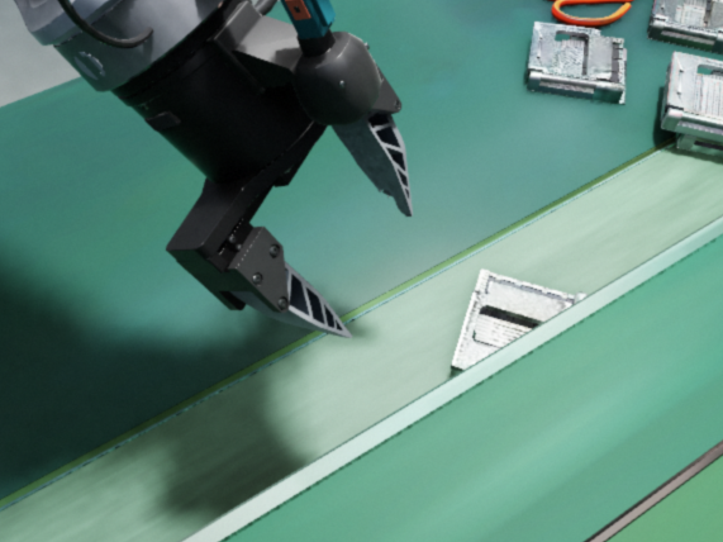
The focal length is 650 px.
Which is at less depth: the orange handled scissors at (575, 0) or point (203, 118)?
Point (203, 118).
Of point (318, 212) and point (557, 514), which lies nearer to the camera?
Point (557, 514).
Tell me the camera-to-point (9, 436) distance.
41.6 cm.
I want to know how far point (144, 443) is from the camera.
41.4 cm.
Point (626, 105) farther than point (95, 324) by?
10.6 cm.
